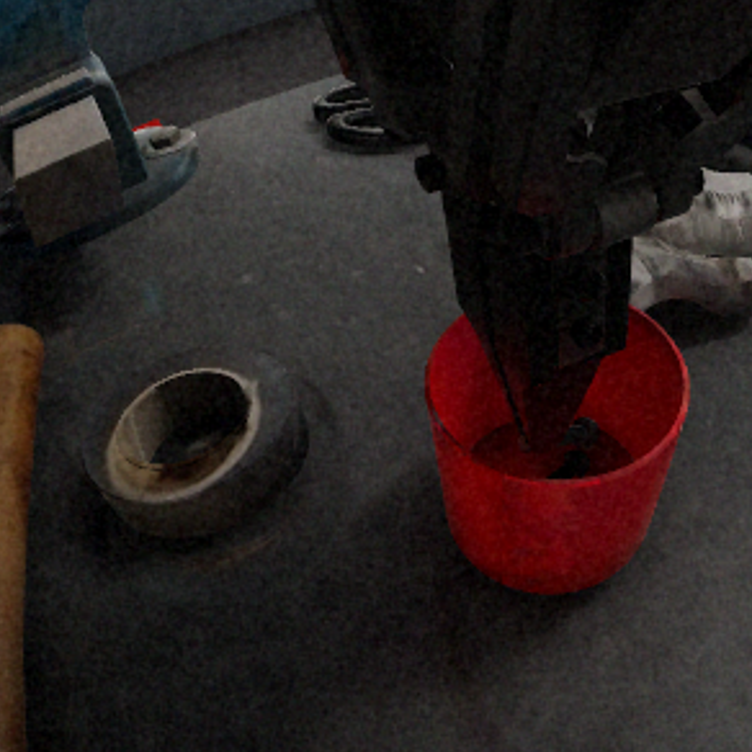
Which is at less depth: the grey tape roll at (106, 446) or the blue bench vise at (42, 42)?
grey tape roll
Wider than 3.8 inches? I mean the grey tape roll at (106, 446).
No
